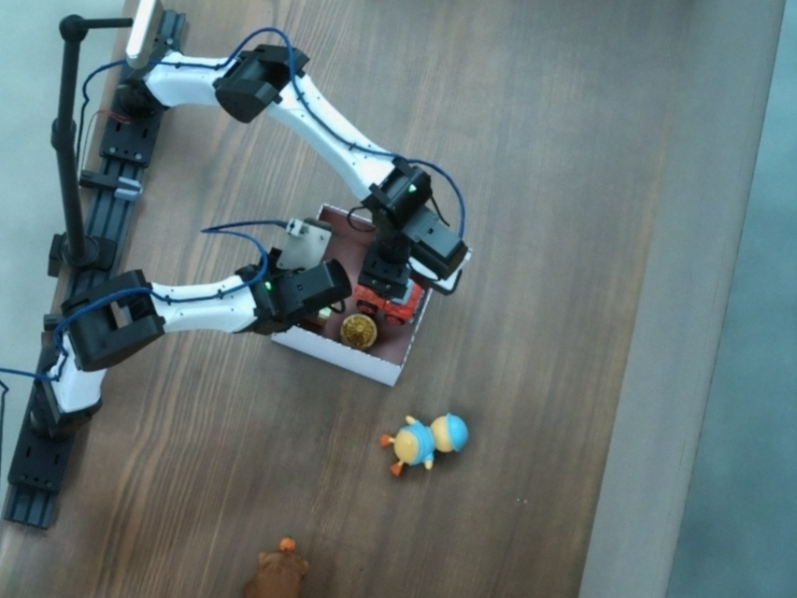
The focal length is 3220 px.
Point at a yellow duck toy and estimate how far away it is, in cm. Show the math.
Pixel: (409, 439)
Endpoints: (397, 455), (458, 418)
Span in the image = sqrt((458 - 397)^2 + (455 - 418)^2) = 71 px
Real span: about 10.1 cm
Depth = focal length * real span / span in the image = 3220 * 10.1 / 71 = 458.1 cm
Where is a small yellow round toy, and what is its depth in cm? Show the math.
Pixel: (360, 330)
Endpoints: (341, 326), (375, 337)
Span in the image = sqrt((375 - 341)^2 + (337 - 326)^2) = 36 px
Real span: about 5.1 cm
Depth = focal length * real span / span in the image = 3220 * 5.1 / 36 = 456.2 cm
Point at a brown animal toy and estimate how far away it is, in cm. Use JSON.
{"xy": [283, 568], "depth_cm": 438.9}
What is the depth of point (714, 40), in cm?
451.4
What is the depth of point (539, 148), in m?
4.706
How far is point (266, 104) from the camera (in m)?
4.209
